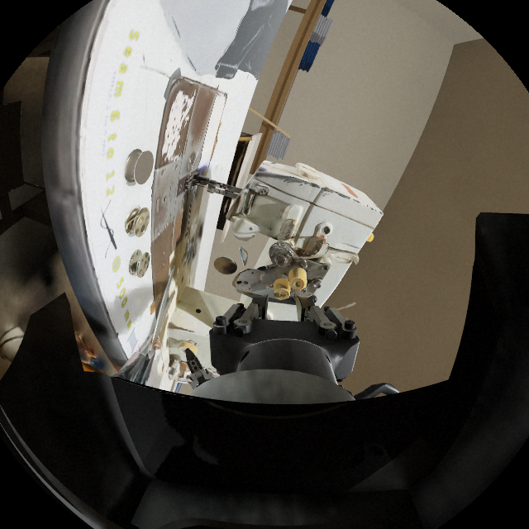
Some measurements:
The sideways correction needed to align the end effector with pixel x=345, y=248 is 0.080 m right.
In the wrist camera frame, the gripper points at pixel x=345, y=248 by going up.
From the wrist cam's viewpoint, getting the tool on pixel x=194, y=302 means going down.
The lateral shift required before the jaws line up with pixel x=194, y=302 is 0.171 m left.
